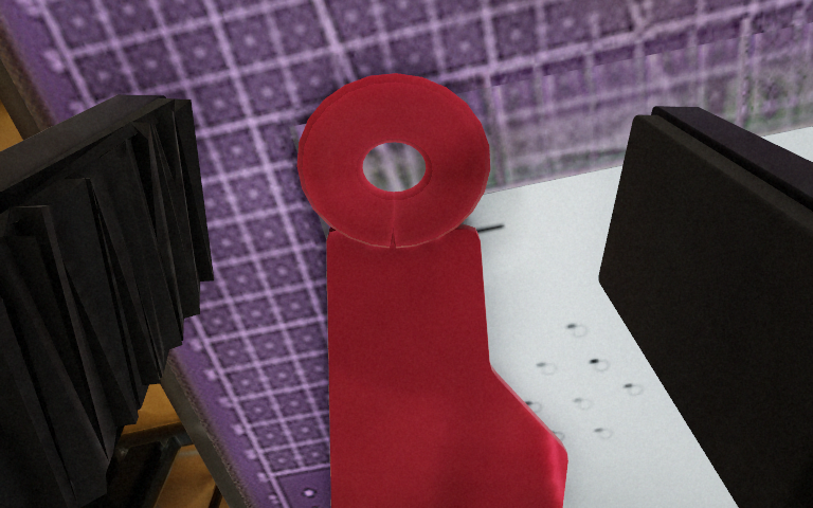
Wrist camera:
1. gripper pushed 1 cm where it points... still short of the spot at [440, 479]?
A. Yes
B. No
A
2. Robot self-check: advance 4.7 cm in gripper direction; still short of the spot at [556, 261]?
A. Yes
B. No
B
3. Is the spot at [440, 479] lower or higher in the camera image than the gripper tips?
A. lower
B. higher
A
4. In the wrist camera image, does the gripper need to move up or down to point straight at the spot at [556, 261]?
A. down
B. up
A
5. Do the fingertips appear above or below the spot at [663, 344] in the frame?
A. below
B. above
B
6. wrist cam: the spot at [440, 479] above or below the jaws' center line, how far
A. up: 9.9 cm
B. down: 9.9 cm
B
